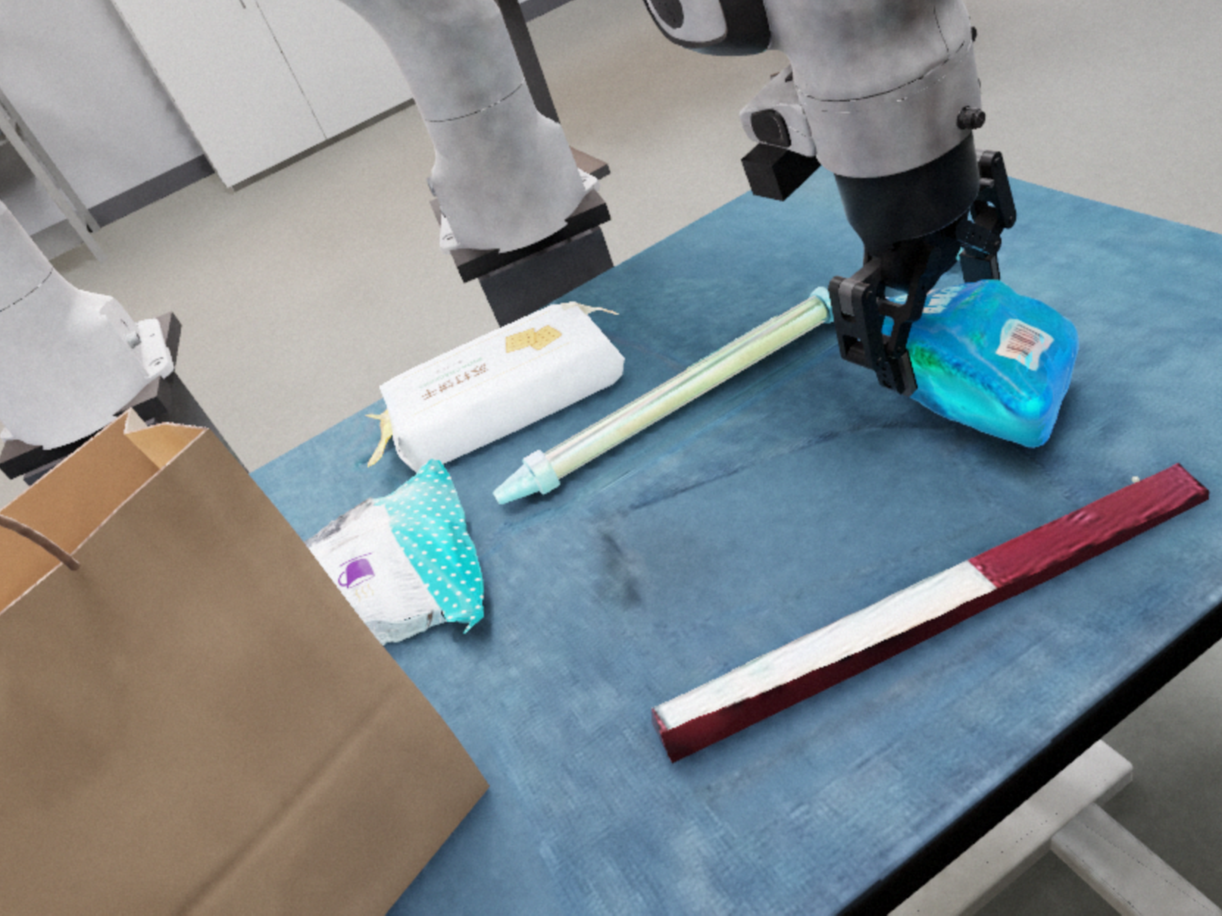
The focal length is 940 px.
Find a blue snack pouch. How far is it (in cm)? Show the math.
Position in the image: (1024, 349)
Endpoints: (964, 424), (1015, 291)
Size in the image = sqrt((1015 - 964)^2 + (424 - 291)^2) = 142 px
True size ≈ 8.8 cm
Distance = focal length * true size / size in the image = 940 * 8.8 / 142 = 58.3 cm
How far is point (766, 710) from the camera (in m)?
0.49
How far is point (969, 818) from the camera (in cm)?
42.9
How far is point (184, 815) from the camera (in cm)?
37.6
